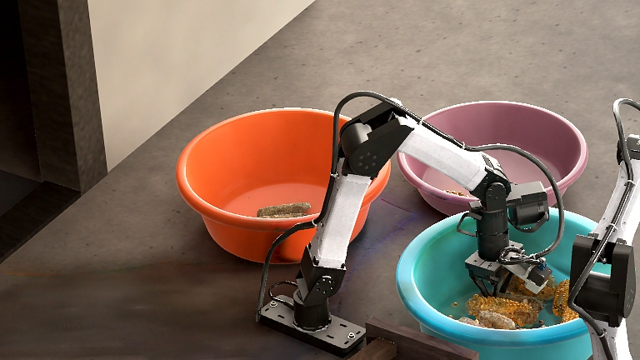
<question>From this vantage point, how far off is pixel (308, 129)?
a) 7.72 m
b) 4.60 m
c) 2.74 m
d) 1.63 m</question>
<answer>b</answer>
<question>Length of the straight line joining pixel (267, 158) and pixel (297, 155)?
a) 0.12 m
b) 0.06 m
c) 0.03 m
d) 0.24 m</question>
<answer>b</answer>
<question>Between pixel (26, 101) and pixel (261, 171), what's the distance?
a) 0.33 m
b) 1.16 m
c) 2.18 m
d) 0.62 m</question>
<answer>d</answer>
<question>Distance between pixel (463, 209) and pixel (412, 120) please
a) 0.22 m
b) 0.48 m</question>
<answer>b</answer>
